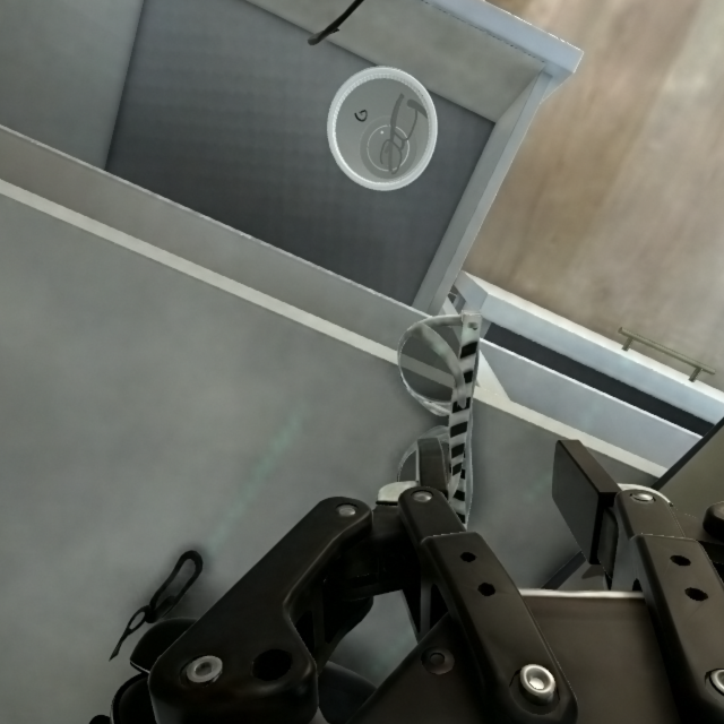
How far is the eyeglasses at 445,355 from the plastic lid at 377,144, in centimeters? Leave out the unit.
40.3
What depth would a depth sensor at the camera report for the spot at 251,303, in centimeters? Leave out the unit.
25.3
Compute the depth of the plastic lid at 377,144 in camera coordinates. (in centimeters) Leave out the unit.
55.7
